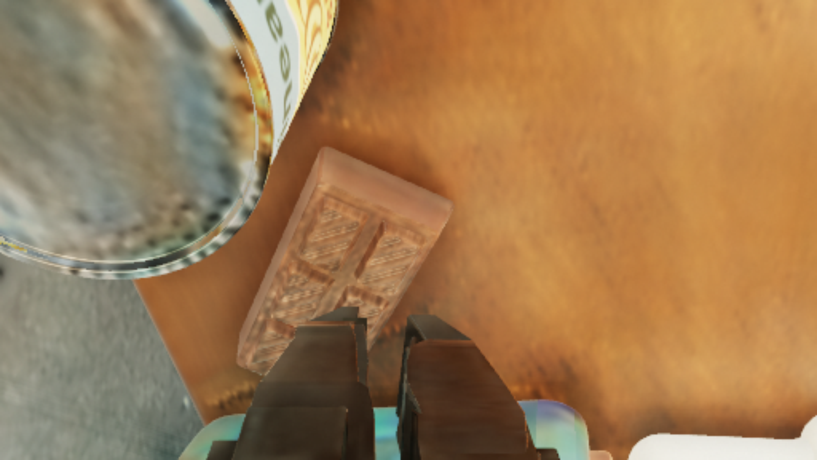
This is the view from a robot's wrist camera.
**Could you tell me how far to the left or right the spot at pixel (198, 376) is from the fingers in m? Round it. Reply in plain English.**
0.05 metres left or so.

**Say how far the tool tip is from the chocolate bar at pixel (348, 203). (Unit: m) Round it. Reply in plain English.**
roughly 0.03 metres

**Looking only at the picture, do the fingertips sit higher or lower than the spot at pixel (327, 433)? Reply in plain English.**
The fingertips are higher in the picture.

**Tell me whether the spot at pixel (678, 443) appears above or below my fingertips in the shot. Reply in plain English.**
In the shot, the spot at pixel (678, 443) is below the fingertips.

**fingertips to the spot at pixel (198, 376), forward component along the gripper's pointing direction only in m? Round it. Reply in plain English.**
0.06 metres more.

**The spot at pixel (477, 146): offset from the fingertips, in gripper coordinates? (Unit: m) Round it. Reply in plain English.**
Go 0.02 metres right, 0.03 metres up and 0.03 metres forward.

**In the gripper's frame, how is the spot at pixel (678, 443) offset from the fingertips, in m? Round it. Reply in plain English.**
Using the gripper's own axes, the move from the fingertips to the spot at pixel (678, 443) is 0.07 metres right, 0.05 metres down and 0.04 metres forward.

